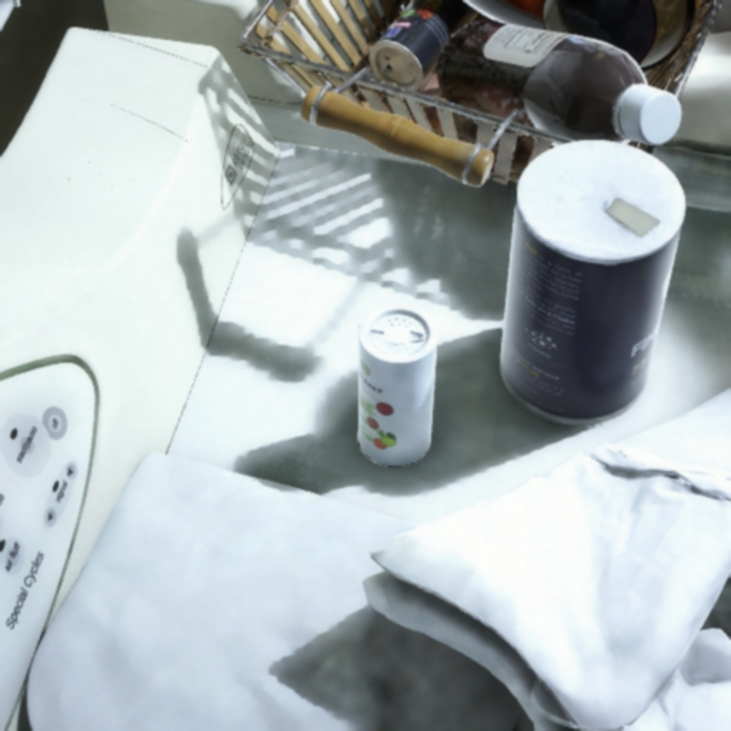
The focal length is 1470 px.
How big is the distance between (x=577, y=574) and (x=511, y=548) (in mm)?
32

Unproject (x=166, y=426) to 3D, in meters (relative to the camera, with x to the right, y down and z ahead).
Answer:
(-0.110, 0.034, 0.813)

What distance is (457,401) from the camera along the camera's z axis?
830mm

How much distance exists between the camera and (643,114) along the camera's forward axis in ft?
2.579

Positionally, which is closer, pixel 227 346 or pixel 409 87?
pixel 227 346

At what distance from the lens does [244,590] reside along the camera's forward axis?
0.727m

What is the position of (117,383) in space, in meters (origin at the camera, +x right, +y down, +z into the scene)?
(-0.132, 0.009, 0.779)

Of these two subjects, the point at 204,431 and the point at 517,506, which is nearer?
the point at 517,506

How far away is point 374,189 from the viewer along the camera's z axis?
0.937 metres

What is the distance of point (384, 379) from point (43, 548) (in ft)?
0.618

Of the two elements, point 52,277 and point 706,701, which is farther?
point 52,277

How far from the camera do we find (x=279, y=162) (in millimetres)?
953

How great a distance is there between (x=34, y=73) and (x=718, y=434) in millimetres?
969

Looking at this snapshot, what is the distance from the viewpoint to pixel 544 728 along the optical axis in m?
0.633

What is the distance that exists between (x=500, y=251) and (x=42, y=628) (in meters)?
0.366

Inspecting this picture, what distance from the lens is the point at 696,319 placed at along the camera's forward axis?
0.865 meters

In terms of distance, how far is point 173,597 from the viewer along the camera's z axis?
0.721 meters
